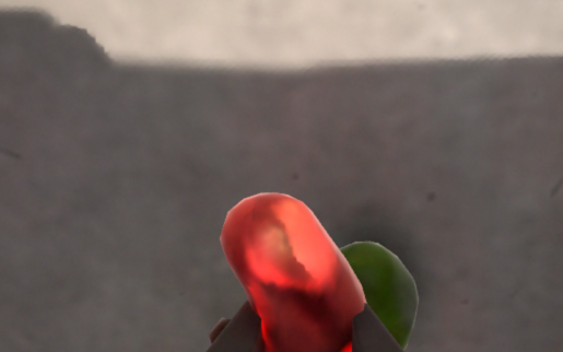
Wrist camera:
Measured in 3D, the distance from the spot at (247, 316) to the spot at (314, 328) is one centimetre.
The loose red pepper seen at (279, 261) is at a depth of nine centimetres.
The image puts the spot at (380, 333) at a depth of ten centimetres.
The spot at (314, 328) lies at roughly ten centimetres from the camera.
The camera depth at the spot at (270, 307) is ten centimetres.
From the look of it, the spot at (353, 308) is ten centimetres from the camera.
